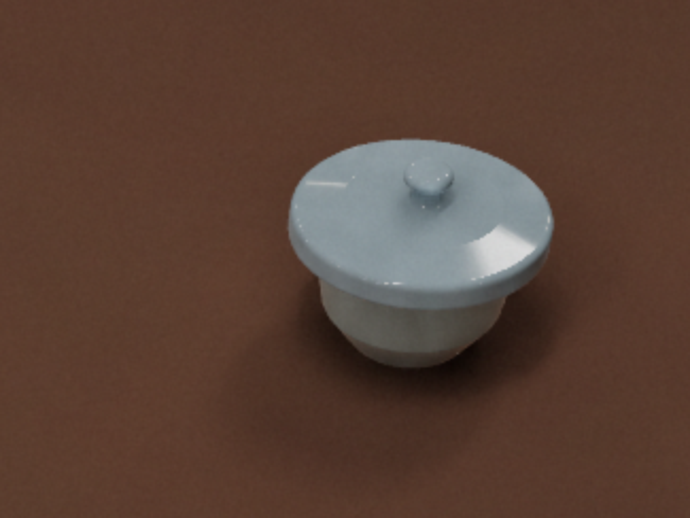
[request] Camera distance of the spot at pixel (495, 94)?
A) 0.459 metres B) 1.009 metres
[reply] B) 1.009 metres
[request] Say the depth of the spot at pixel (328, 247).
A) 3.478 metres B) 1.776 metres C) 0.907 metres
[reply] C) 0.907 metres
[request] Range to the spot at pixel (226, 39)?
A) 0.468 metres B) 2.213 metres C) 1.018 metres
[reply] C) 1.018 metres
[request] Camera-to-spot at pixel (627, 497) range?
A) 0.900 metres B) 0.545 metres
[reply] A) 0.900 metres
